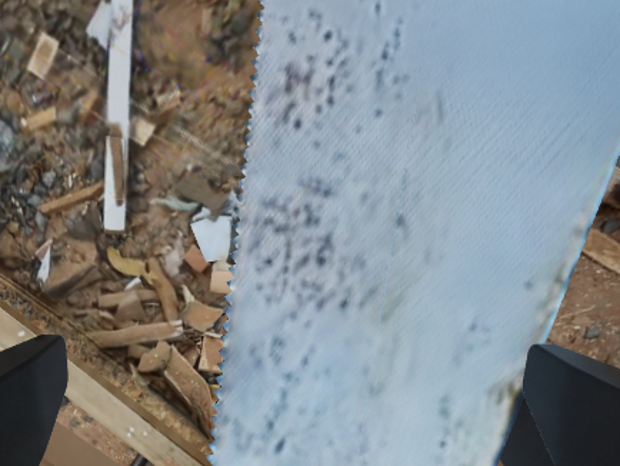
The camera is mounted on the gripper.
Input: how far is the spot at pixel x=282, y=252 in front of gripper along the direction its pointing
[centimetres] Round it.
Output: 4
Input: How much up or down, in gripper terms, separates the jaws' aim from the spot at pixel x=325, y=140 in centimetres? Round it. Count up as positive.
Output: 4
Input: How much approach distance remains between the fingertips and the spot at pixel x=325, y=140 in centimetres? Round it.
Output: 5
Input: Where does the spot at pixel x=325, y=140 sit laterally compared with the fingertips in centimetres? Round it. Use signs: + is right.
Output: 1
